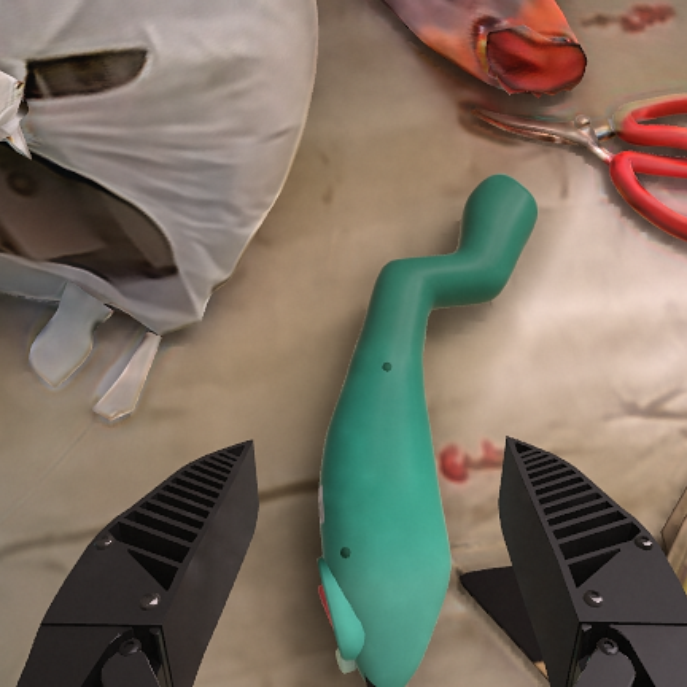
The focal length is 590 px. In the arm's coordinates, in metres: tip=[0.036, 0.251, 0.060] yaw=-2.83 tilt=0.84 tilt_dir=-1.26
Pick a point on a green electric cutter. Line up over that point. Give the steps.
Green electric cutter: at (396, 498)
Going straight down, the gripper lands at: (383, 489)
Offset right in the image ≈ 0.005 m
Offset up in the image ≈ -0.004 m
Image right, in the arm's axes = (cos(yaw), sin(yaw)) = (cos(-2.83), sin(-2.83)) = (-0.952, -0.307)
Image up, in the arm's axes = (-sin(yaw), cos(yaw)) = (0.307, -0.952)
Move = offset right · image right + offset up · image up = 0.005 · (-0.952, -0.307) + (-0.004) · (0.307, -0.952) = (-0.006, 0.002) m
New position = tip + move = (0.036, 0.251) + (-0.006, 0.002) = (0.030, 0.253) m
Length of the move = √((-0.006)² + 0.002²) = 0.006 m
Lined up to begin with (within 0.02 m)? 0.006 < 0.02, so yes
